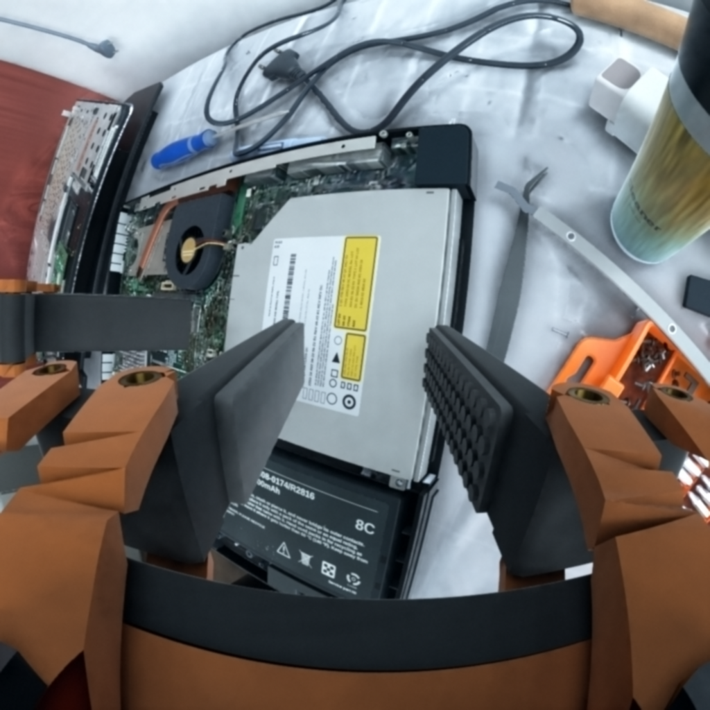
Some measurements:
What's the length of the vector from the black cooling fan at (x=204, y=239) to the dark grey tweezers at (x=506, y=299) in inches?
Answer:
7.4 inches
distance camera the long metal strip at (x=670, y=325)
Use inches.
Answer:
3.9 inches
Give me the range from the camera to the blue screwdriver at (x=209, y=137). Use inches.
Answer:
8.8 inches
The dark grey tweezers at (x=506, y=299) or the black power cord at (x=287, y=64), which one's closer?
Answer:
The dark grey tweezers
In this picture, how far from the camera is the point at (x=413, y=625) in inches?
Answer:
0.6 inches
Give the depth of the point at (x=404, y=303) relative to the camera. Use inches.
Answer:
5.9 inches
